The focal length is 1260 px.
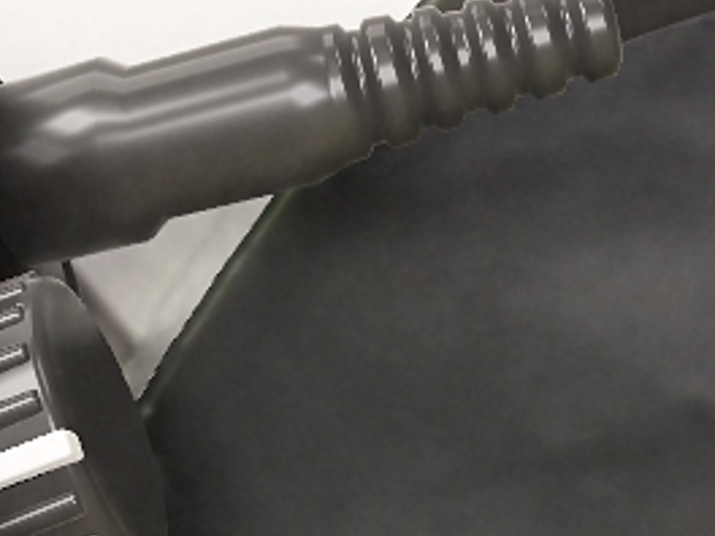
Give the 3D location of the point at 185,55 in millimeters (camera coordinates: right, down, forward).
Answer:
(-15, -18, 106)

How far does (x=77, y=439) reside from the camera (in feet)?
0.225

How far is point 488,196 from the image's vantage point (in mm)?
137

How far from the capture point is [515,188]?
0.451ft

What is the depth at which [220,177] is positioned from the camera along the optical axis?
105 millimetres

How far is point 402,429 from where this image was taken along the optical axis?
130 millimetres

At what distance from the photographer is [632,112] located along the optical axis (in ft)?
0.459

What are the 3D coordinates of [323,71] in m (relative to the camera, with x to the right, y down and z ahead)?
(-0.003, -0.016, 0.103)

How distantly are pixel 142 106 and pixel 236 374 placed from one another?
38 millimetres

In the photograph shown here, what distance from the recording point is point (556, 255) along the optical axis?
135 mm

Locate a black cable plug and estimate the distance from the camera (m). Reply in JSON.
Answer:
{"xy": [334, 87], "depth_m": 0.103}

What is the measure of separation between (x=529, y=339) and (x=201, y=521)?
0.124 feet

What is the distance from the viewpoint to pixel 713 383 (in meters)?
0.131
